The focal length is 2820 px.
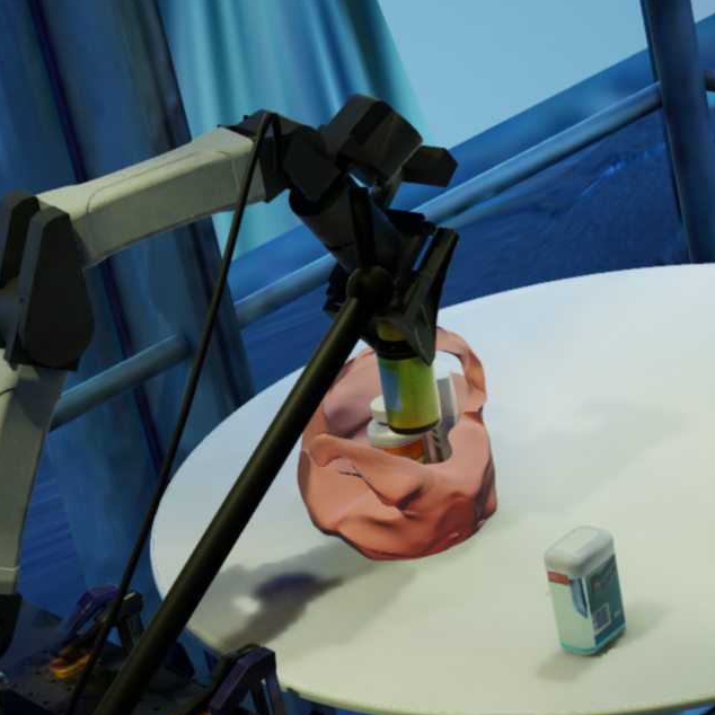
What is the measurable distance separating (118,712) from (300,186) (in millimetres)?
614

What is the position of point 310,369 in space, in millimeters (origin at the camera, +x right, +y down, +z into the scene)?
(-32, 8, 1931)

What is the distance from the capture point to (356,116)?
2.40m

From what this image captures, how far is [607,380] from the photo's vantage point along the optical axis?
2.88 meters

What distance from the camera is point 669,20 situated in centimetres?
392.2

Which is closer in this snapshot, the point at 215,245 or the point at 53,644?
the point at 53,644

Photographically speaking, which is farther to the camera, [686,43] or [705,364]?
[686,43]

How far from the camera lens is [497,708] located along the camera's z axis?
2.35 meters

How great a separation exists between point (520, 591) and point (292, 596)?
21.6cm

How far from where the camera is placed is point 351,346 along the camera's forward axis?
1.94 m

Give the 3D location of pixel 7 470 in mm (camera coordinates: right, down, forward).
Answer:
(-285, 92, 2299)

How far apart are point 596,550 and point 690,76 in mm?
1702

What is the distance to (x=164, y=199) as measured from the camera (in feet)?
7.57

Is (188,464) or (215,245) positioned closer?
(188,464)

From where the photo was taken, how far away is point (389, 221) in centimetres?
245.7

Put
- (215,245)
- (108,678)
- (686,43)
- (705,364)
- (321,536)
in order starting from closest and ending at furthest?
(108,678), (321,536), (705,364), (215,245), (686,43)

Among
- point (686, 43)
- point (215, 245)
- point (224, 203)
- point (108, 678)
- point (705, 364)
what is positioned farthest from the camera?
point (686, 43)

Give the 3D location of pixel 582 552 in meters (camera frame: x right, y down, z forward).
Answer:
(0.188, 0.163, 2.365)

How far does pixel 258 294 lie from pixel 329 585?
107.6cm

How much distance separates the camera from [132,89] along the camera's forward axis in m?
3.39

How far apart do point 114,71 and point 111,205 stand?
1148mm

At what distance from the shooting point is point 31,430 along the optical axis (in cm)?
230.0

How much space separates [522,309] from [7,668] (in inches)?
31.03
